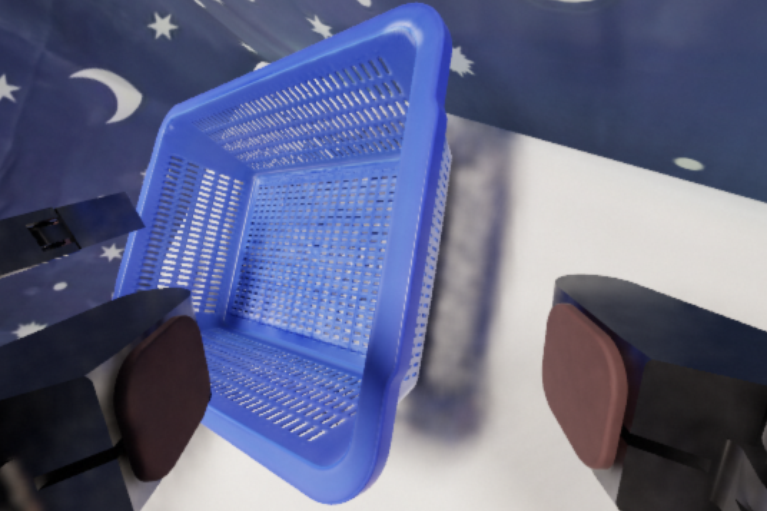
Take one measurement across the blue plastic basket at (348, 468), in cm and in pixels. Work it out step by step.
Actual span ≈ 26.0 cm
Edges: (246, 453), (314, 44)
Span in pixels = √((314 - 246)² + (453 - 44)²) = 415 px
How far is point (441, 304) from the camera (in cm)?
25.6
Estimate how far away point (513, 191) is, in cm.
24.1
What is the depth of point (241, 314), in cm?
38.9
